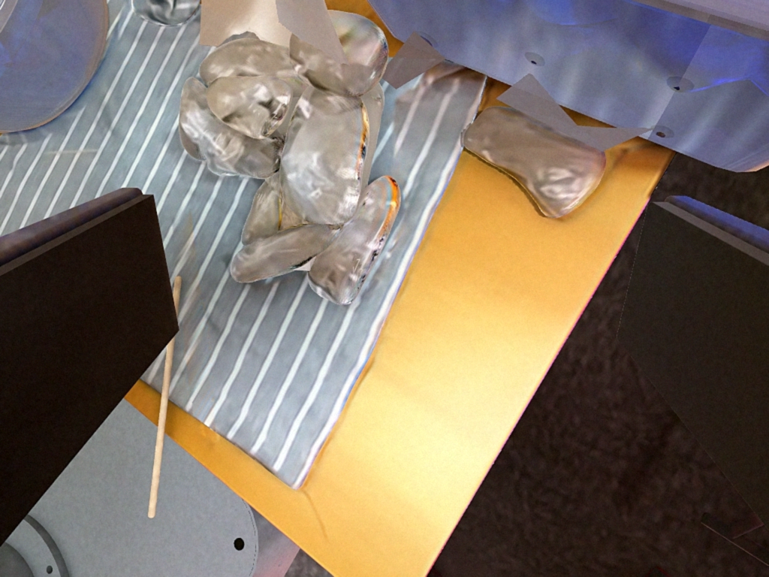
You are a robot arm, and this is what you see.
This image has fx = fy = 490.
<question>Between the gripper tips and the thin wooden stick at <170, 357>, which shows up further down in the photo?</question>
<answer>The thin wooden stick at <170, 357>.</answer>
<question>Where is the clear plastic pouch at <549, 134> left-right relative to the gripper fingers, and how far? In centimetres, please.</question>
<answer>Right: 9.1 cm.</answer>
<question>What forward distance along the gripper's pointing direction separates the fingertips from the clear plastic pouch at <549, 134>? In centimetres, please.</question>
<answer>22.5 cm.</answer>
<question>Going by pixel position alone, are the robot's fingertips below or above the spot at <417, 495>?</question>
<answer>Above.</answer>
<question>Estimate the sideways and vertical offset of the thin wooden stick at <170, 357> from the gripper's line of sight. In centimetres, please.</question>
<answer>Left: 16.3 cm; down: 15.6 cm.</answer>
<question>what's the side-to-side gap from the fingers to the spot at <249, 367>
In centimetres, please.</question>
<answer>Left: 10.1 cm.</answer>
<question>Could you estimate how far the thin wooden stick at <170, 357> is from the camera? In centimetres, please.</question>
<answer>35.3 cm.</answer>
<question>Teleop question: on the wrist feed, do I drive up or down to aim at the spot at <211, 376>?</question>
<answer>Down.</answer>
